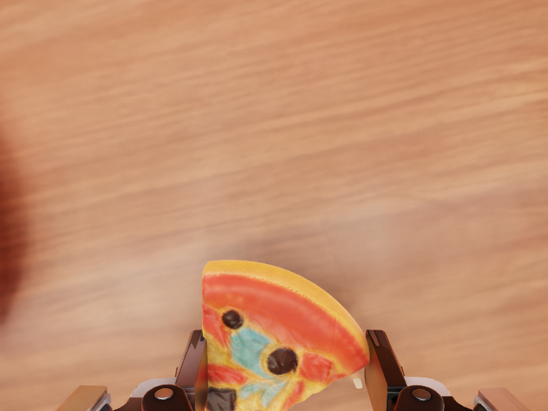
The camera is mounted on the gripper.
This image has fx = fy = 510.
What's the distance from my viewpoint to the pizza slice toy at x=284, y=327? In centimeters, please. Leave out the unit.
16.9
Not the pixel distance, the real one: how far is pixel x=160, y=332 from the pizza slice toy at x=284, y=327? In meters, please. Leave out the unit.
0.071
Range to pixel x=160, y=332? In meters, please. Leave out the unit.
0.216
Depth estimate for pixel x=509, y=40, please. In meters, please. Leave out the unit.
0.188
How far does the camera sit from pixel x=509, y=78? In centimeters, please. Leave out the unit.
19.1
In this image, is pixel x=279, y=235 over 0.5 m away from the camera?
no
